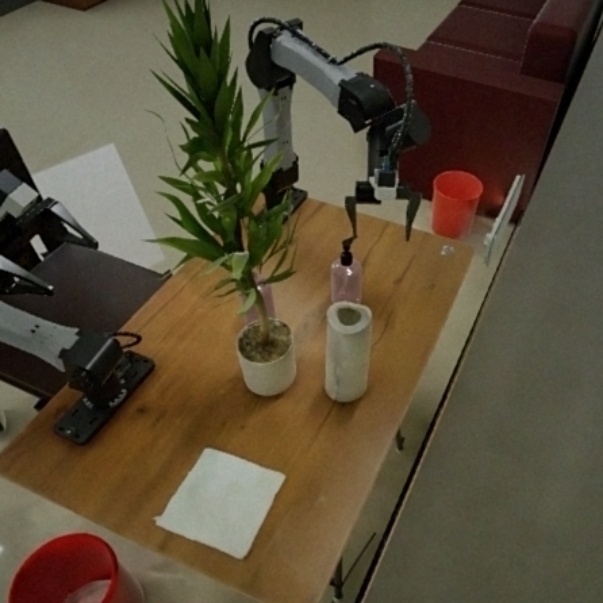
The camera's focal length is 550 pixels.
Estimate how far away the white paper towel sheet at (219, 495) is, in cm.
86.9
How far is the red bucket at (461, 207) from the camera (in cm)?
234.1
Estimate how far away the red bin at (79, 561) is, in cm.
132.1
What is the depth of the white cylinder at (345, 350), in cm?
95.0
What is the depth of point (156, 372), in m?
1.06
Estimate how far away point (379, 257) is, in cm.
130.9
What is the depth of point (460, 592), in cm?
150.1
